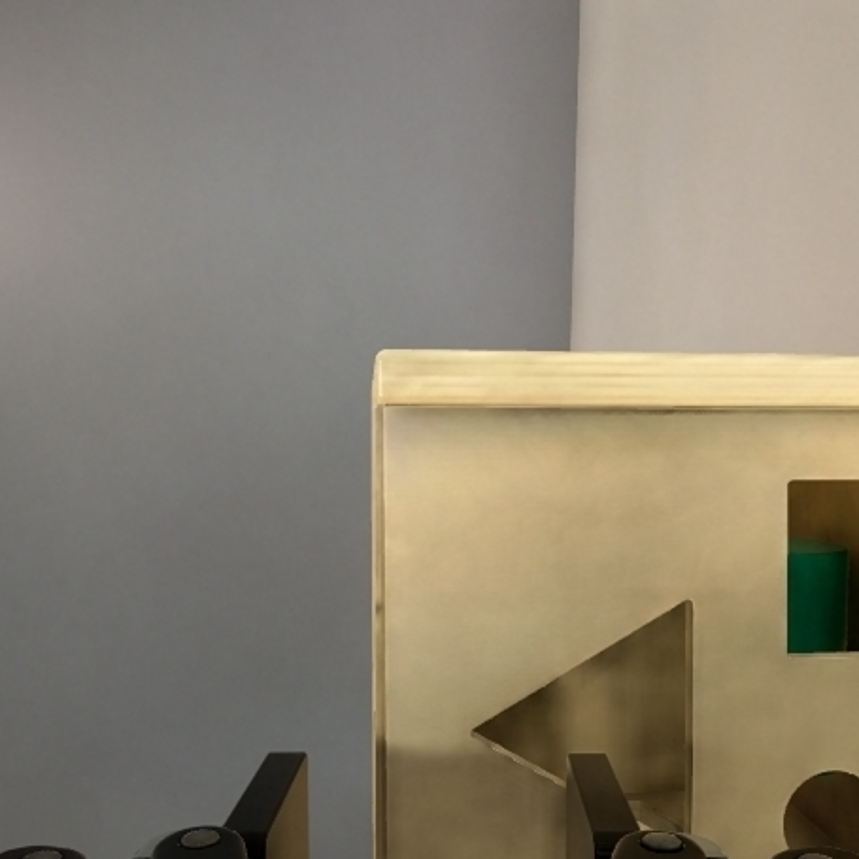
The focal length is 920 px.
### Estimate how far the point at (725, 572) sits to the left or right of the gripper tips.
Right 5.6 cm.

### In the eye-in-hand camera, how far vertically is the point at (725, 572) from the gripper's approach line?
Up 4.1 cm.

